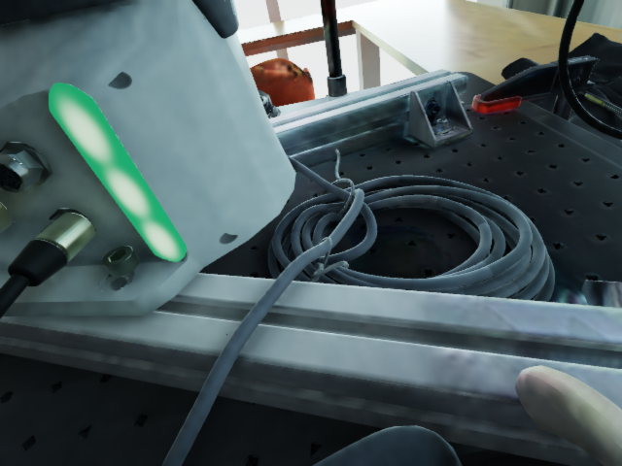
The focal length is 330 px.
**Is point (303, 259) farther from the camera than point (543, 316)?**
yes

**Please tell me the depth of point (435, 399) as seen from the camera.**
around 10.6 cm

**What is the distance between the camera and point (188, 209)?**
around 14.6 cm

